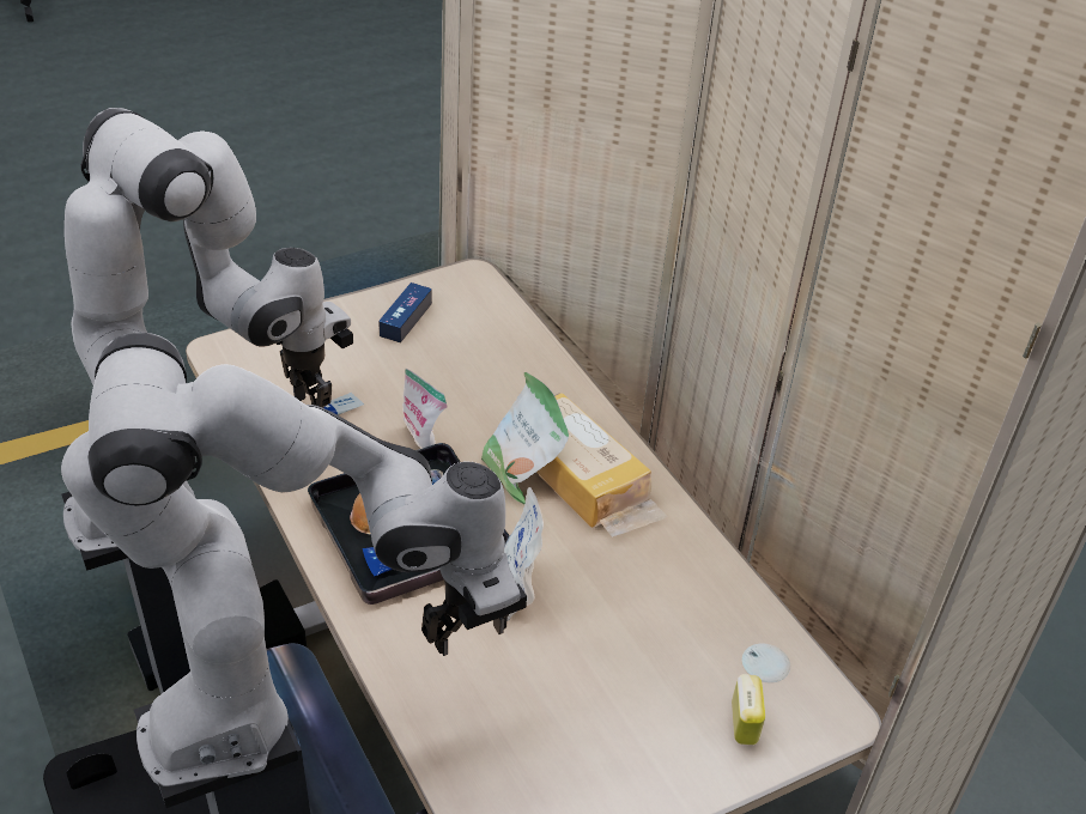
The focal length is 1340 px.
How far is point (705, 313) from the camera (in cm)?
267.1
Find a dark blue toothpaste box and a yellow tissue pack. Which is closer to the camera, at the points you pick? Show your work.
Dark blue toothpaste box: pixel (419, 302), depth: about 272.1 cm
Yellow tissue pack: pixel (612, 485), depth: about 231.4 cm
Comparison: 231.4 < 272.1
Answer: yellow tissue pack
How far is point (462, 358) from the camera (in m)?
2.66
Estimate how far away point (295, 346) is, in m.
2.35
